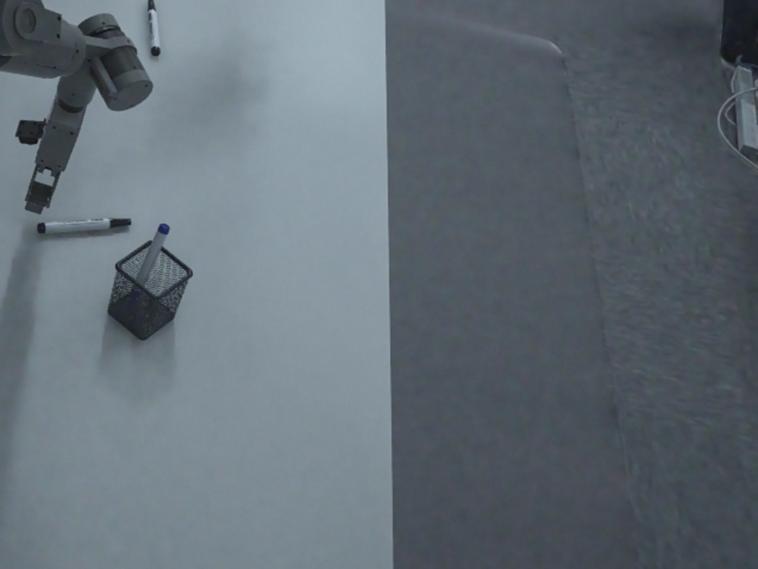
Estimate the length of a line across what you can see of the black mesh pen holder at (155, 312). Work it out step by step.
True span ≈ 11.9 cm
Edges: (119, 323), (173, 255)
Apparent span = sqrt((173 - 119)^2 + (323 - 255)^2) = 87 px
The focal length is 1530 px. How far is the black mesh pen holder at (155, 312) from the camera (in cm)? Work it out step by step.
Depth = focal length * true span / apparent span = 1530 * 11.9 / 87 = 209.3 cm
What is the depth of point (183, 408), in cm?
198.3
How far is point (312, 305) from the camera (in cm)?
216.9
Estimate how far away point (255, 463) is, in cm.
195.4
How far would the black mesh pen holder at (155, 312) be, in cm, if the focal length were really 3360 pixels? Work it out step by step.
Depth = focal length * true span / apparent span = 3360 * 11.9 / 87 = 459.6 cm
